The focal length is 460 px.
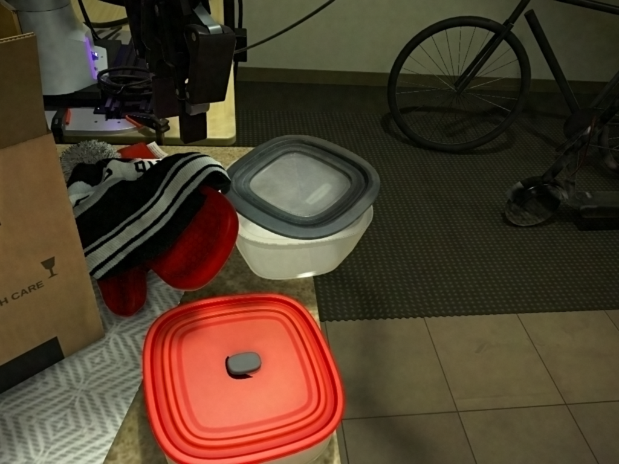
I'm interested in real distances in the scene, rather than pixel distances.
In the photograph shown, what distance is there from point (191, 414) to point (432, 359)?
1.262 meters

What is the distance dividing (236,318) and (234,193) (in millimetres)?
154

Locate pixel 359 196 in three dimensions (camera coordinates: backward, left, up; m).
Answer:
(-0.550, -0.060, 0.042)

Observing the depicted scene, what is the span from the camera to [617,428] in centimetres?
137.9

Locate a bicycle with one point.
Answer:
(427, 33)

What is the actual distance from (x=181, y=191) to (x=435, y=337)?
49.18 inches

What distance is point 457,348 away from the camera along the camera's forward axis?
5.049ft

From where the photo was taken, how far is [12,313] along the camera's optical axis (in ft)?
1.267

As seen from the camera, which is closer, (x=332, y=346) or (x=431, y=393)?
(x=431, y=393)

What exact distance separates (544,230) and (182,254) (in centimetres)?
193.3

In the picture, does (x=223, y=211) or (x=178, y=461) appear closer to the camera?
(x=178, y=461)

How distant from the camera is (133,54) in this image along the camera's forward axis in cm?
103.1

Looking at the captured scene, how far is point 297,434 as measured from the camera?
14.65 inches

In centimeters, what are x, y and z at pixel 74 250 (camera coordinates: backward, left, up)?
(-40.1, 20.2, -1.6)

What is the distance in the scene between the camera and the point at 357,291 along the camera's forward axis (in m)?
1.682

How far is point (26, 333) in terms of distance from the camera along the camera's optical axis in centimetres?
40.8

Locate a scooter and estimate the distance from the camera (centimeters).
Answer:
(525, 201), 194.4 centimeters

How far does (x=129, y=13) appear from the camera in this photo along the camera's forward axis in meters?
0.381
